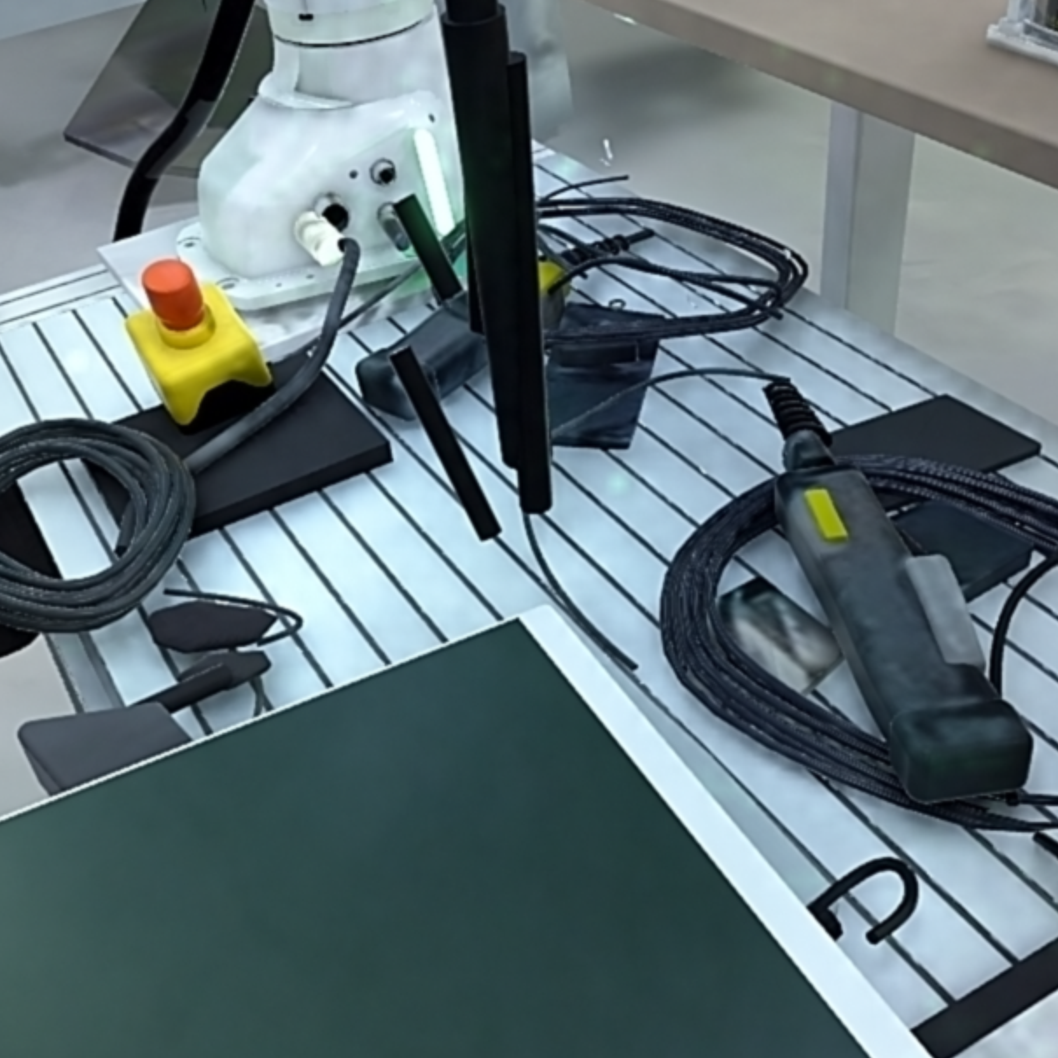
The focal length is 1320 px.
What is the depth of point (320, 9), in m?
0.827
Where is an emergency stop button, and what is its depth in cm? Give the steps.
Pixel: (189, 382)
Endpoints: (154, 262), (231, 417)
Size in the image = √((231 - 154)² + (417 - 262)²) = 173 px
Actual size ≈ 9.9 cm
Depth = focal length × actual size / size in the image = 1320 × 9.9 / 173 = 75.5 cm
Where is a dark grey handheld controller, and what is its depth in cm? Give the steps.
Pixel: (938, 651)
Endpoints: (827, 618), (947, 560)
Size in the image = √((947 - 827)² + (618 - 560)²) = 133 px
Actual size ≈ 5.6 cm
Depth = focal length × actual size / size in the image = 1320 × 5.6 / 133 = 55.6 cm
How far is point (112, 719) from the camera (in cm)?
57.4
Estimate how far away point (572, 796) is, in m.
0.488
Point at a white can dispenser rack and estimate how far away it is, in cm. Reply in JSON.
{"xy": [1043, 28], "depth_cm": 71.8}
